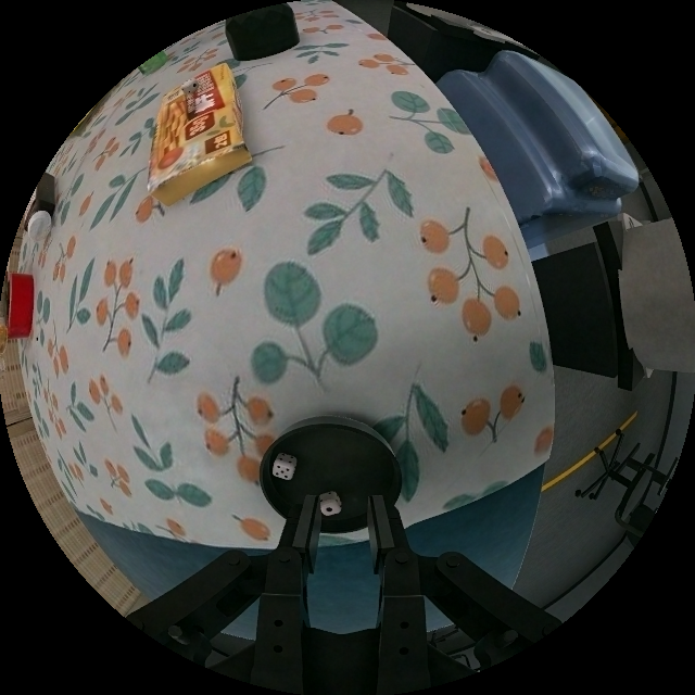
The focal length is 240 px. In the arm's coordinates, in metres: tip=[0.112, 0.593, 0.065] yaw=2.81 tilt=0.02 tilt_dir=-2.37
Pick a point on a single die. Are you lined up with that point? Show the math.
Single die: pixel (280, 465)
Going straight down, the gripper lands at: (344, 479)
Offset right in the picture ≈ -0.036 m
Offset up in the picture ≈ 0.017 m
Picture right, in the arm's axes = (cos(yaw), sin(yaw)) = (cos(2.81), sin(2.81)) = (-0.946, 0.326)
Picture up, in the arm's axes = (-sin(yaw), cos(yaw)) = (-0.326, -0.946)
Move = offset right × picture right + offset up × picture up = -0.036 × (-0.946, 0.326) + 0.017 × (-0.326, -0.946) = (0.029, -0.028) m
Target = tip + move = (0.112, 0.593) + (0.029, -0.028) = (0.141, 0.565) m
Length of the move = √(0.029² + (-0.028)²) = 0.040 m
Lined up (within 0.02 m)? 0.040 ≥ 0.02, so no
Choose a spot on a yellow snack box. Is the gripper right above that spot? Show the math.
Yellow snack box: pixel (204, 138)
Going straight down, the gripper lands at: (344, 479)
Offset right in the picture ≈ -0.092 m
Offset up in the picture ≈ 0.220 m
Picture right, in the arm's axes = (cos(yaw), sin(yaw)) = (cos(2.81), sin(2.81)) = (-0.946, 0.326)
Picture up, in the arm's axes = (-sin(yaw), cos(yaw)) = (-0.326, -0.946)
Move = offset right × picture right + offset up × picture up = -0.092 × (-0.946, 0.326) + 0.220 × (-0.326, -0.946) = (0.015, -0.238) m
Target = tip + move = (0.112, 0.593) + (0.015, -0.238) = (0.127, 0.355) m
Length of the move = √(0.015² + (-0.238)²) = 0.238 m
Lined up (within 0.02 m)? 0.238 ≥ 0.02, so no
